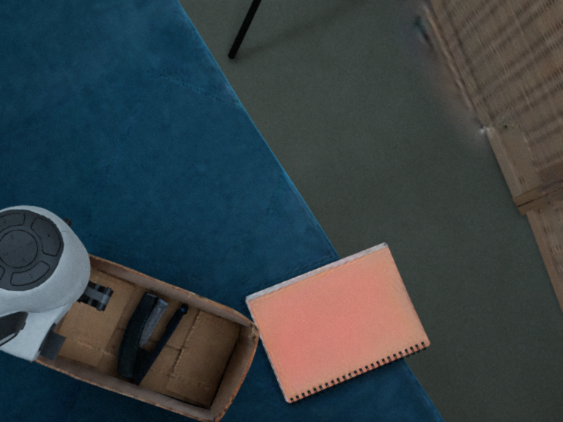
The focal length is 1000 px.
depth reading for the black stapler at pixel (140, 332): 1.3 m.
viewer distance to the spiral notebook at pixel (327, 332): 1.3 m.
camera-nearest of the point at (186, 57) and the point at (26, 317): The point at (26, 317).
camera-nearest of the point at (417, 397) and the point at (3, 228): The point at (3, 228).
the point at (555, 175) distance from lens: 1.9 m.
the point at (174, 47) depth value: 1.3 m.
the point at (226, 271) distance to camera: 1.3 m.
